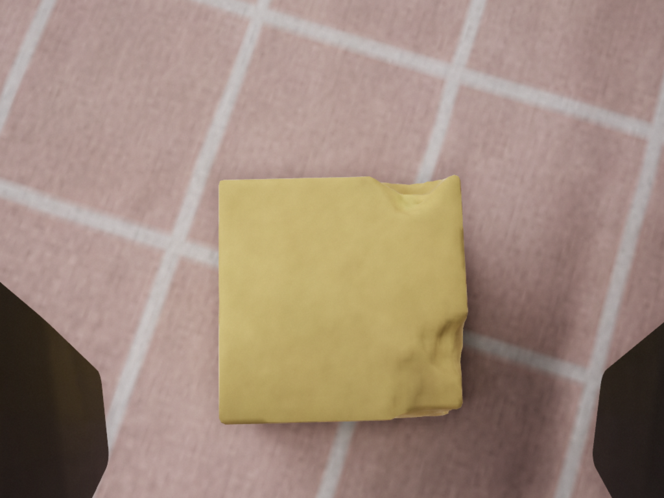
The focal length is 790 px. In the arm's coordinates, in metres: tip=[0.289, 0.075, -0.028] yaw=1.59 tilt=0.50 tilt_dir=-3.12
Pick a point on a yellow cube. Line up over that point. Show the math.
Yellow cube: at (361, 340)
Where the gripper would land: (348, 409)
Error right in the picture ≈ 0.001 m
Error up in the picture ≈ 0.009 m
Picture right, in the arm's axes = (cos(yaw), sin(yaw)) = (cos(1.59), sin(1.59)) = (-0.019, 1.000)
Picture up, in the arm's axes = (-sin(yaw), cos(yaw)) = (-1.000, -0.019)
Move = error right * picture right + error up * picture up = 0.001 * (-0.019, 1.000) + 0.009 * (-1.000, -0.019) = (-0.009, 0.001) m
Goal = tip + move = (0.289, 0.075) + (-0.009, 0.001) = (0.280, 0.076) m
Distance to move = sqrt((-0.009)^2 + 0.001^2) = 0.009 m
Lined up to begin with (within 0.02 m)? 0.009 < 0.02, so yes
